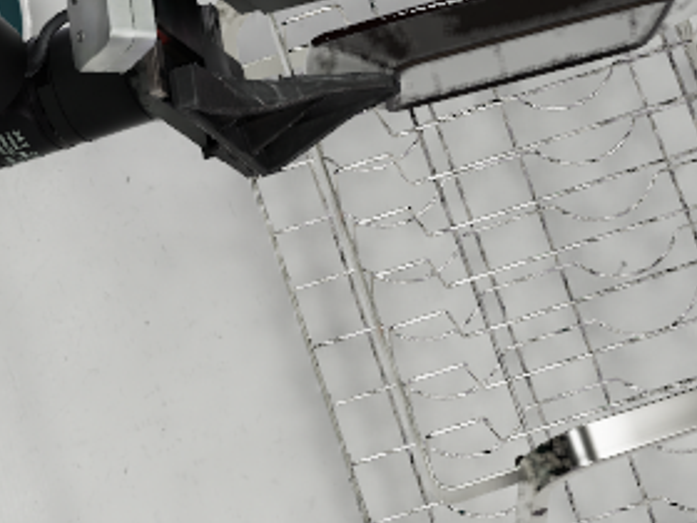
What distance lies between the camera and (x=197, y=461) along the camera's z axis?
6.854 ft

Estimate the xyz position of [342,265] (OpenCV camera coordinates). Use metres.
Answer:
(-0.004, 0.002, 2.125)

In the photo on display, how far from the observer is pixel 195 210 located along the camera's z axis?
213.9cm

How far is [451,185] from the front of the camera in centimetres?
213.8

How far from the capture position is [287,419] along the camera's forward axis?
209.6 cm

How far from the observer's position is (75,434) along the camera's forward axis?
6.880 feet

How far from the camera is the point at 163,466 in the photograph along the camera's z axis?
2.09 meters

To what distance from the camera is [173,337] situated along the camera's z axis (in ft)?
6.94

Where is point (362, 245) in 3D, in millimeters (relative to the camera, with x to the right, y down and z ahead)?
(9, -10, 2128)

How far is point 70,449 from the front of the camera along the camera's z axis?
2.09 metres

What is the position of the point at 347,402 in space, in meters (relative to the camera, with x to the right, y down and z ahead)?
(-0.001, 0.084, 2.043)

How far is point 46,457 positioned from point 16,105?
19.67 inches

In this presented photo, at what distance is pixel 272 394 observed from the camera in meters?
2.10
